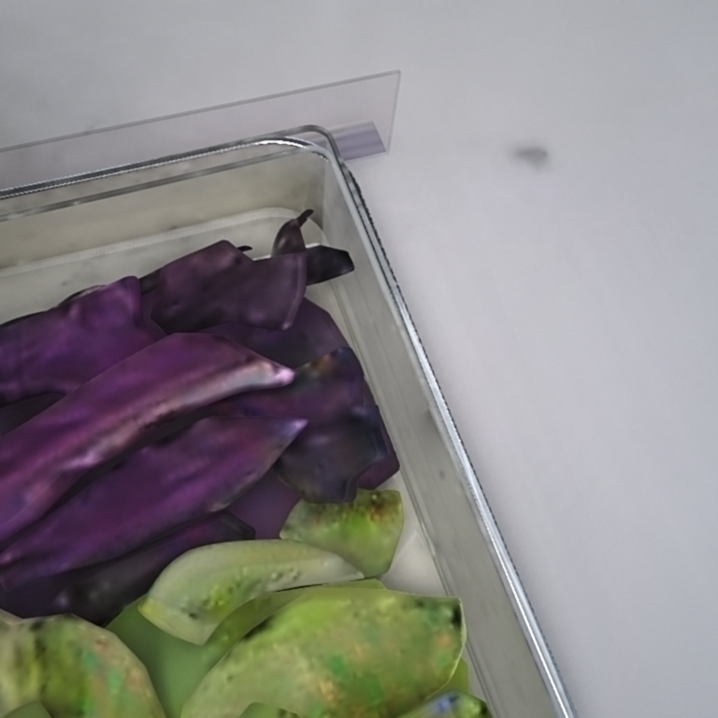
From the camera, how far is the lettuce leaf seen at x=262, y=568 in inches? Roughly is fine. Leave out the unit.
5
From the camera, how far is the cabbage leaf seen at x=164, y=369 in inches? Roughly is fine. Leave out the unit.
6
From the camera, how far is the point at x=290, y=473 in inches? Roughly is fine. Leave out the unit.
6
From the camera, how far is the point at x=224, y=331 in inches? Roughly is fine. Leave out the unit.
7
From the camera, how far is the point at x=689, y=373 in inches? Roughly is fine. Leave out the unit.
8
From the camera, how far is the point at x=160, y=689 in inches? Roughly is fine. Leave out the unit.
5
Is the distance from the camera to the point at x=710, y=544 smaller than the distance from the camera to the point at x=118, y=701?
no
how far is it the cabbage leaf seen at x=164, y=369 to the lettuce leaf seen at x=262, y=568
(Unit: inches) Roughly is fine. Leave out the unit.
2
